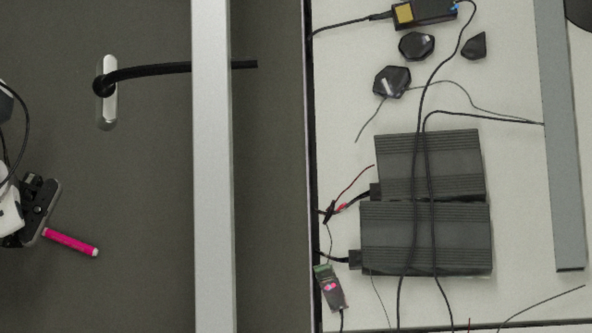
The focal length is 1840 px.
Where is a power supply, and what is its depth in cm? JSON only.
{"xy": [462, 166], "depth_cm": 313.6}
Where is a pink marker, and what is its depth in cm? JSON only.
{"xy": [49, 234], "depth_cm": 319.4}
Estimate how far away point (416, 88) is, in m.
3.24
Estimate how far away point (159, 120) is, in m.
3.25
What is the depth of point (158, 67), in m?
2.07
